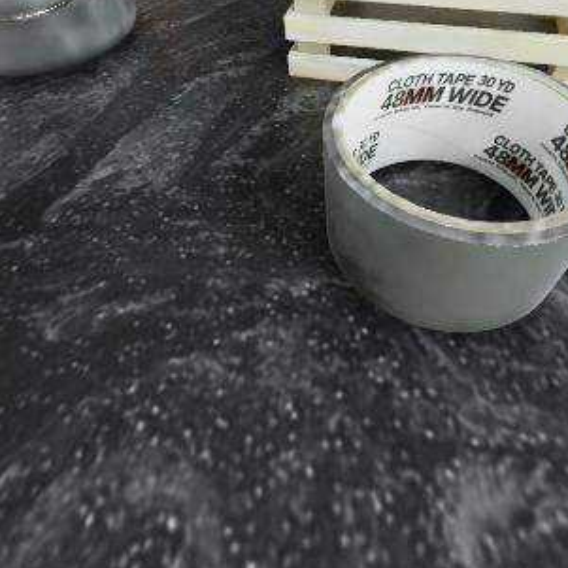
(1) In terms of depth, which comes first from the camera: the spot at pixel (400, 438) or the small silver pot at (72, 19)?
Solution: the spot at pixel (400, 438)
(2) Camera distance of the spot at pixel (416, 485), in cm?
Solution: 12.0cm
(3) Give me the depth of the spot at pixel (542, 182). (Unit: cm)
Solution: 13.9cm
(4) Which is the more faraway one, the spot at pixel (414, 19) or the spot at pixel (199, 468)?
Solution: the spot at pixel (414, 19)
(5) what depth is the spot at pixel (272, 70) at
(Unit: cm)
Solution: 22.0cm
